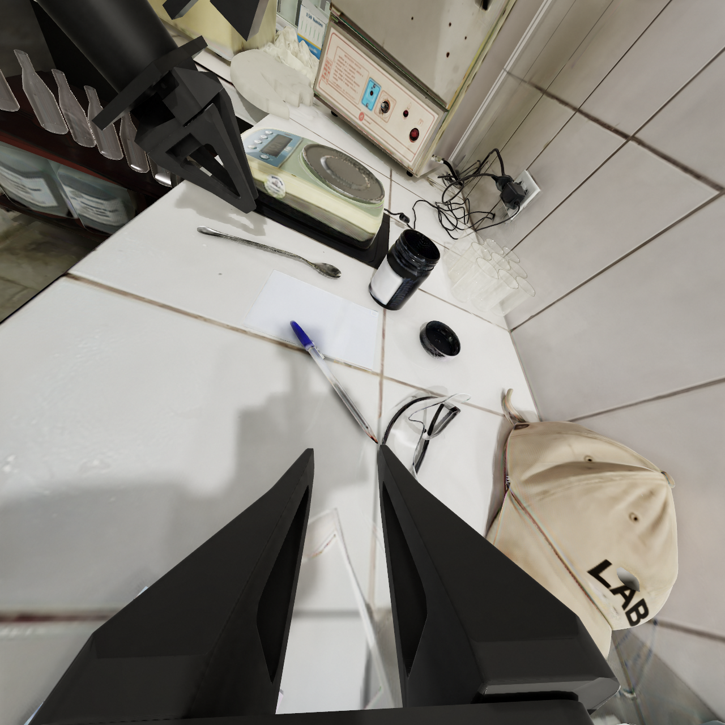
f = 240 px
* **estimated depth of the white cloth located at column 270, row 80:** 57.0 centimeters
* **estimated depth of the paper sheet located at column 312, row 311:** 29.5 centimeters
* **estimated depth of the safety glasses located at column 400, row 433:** 24.1 centimeters
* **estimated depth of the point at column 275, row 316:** 26.9 centimeters
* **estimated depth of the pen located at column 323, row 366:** 25.4 centimeters
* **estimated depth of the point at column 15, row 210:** 90.5 centimeters
